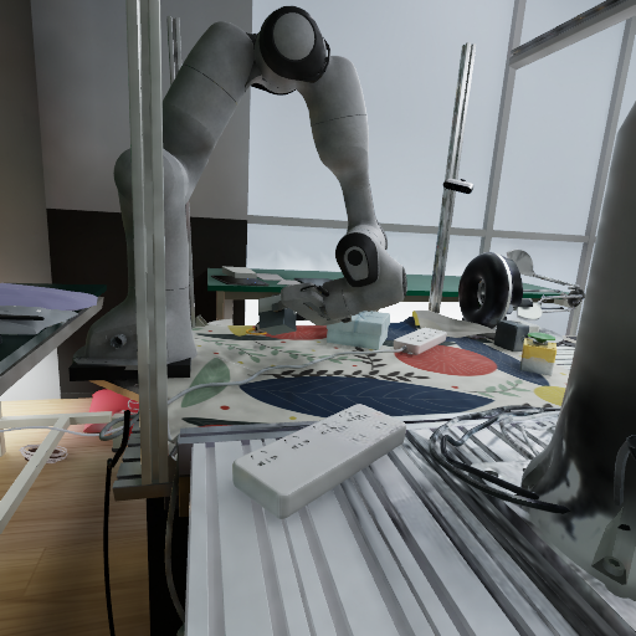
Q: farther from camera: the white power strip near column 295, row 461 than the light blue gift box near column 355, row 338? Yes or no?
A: no
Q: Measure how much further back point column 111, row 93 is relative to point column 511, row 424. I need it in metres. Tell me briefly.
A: Roughly 1.595 m.
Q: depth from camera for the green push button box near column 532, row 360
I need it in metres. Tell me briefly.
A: Somewhere near 1.033 m.
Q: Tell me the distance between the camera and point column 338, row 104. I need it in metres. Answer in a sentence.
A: The depth is 0.786 m.
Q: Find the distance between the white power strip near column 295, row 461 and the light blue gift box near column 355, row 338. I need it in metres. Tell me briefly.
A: ~0.751 m
